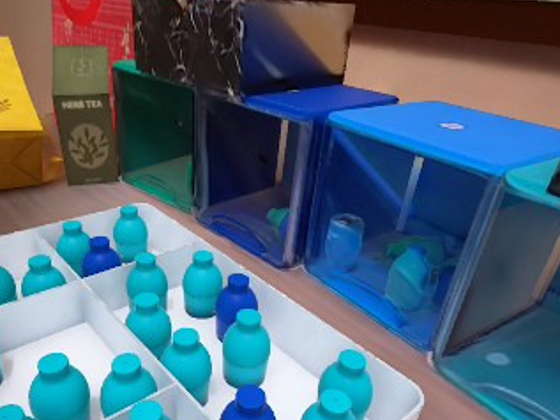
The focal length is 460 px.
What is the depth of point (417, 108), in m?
0.324
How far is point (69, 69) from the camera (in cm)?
43.2
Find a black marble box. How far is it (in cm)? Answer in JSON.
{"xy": [244, 36], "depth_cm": 30.2}
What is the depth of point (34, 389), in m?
0.194
